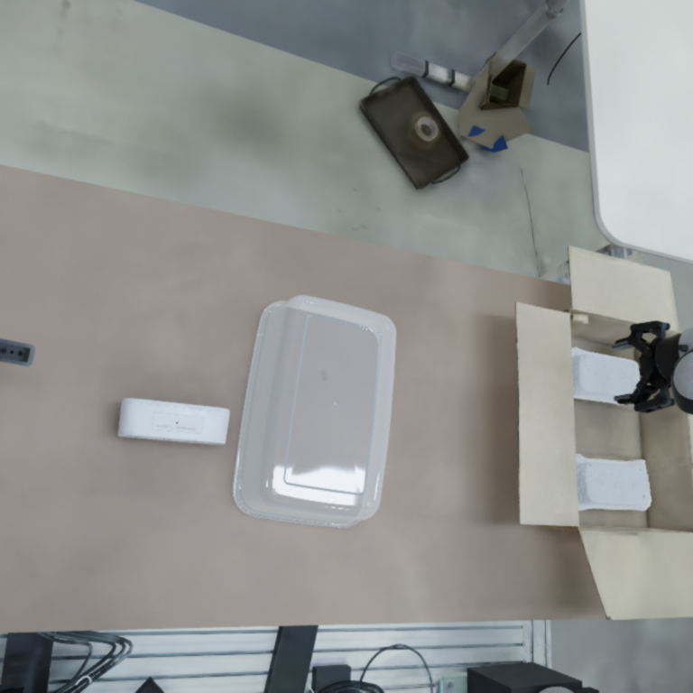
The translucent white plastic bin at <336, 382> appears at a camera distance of 85.3 centimeters.
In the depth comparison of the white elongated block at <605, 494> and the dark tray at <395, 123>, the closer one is the white elongated block.
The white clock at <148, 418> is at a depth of 78.1 centimeters.
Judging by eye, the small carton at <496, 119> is 231.1 centimeters from the camera.
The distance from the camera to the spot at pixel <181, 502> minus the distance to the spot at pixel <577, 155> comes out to -171.7 centimeters.
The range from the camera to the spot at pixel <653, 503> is 111.7 centimeters.
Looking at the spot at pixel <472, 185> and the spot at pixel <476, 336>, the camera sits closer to the spot at pixel <476, 336>.
